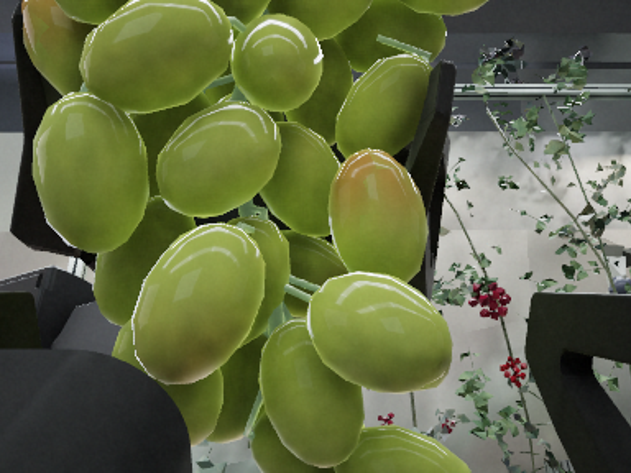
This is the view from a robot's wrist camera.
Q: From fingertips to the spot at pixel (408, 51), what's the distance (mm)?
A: 67
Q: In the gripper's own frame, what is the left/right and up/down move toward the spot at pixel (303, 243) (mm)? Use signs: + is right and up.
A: 4, 13
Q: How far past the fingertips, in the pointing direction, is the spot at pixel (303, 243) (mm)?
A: 13
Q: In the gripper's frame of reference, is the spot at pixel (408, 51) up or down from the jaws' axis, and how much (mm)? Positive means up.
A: 54
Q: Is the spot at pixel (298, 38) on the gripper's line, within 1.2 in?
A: No
